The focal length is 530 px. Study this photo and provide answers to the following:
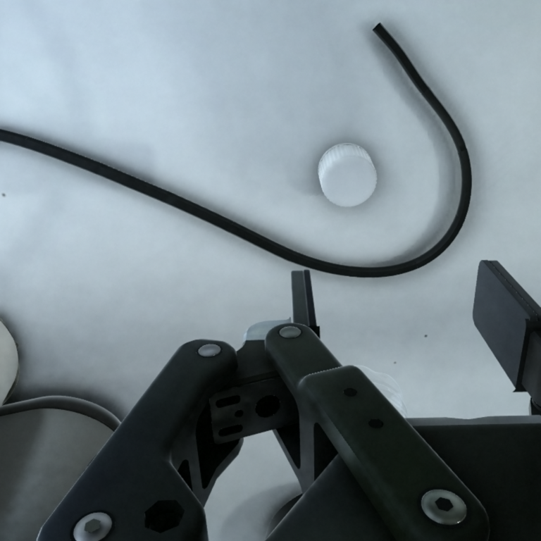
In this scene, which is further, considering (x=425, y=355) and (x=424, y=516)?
(x=425, y=355)

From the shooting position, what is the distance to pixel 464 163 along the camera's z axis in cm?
25.8

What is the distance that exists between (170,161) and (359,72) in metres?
0.102

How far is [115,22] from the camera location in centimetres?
23.8

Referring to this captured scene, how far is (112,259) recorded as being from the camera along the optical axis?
0.300m

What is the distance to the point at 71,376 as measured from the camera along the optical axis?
34.4 cm

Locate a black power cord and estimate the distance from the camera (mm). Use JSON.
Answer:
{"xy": [465, 199], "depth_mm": 268}

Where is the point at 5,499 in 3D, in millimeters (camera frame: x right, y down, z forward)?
(-140, 121, 280)

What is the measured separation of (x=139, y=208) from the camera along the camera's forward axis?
284 millimetres

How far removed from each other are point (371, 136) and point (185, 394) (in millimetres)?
195

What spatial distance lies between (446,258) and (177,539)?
0.834ft

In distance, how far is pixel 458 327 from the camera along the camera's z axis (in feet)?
1.056

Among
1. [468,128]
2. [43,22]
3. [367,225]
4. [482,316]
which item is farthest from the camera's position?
[367,225]

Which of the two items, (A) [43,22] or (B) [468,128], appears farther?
(B) [468,128]

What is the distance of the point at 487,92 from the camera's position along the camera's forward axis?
0.252m

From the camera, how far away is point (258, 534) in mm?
427

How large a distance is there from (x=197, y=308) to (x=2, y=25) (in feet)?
0.564

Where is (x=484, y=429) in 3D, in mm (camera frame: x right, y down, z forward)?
(38, 28, 94)
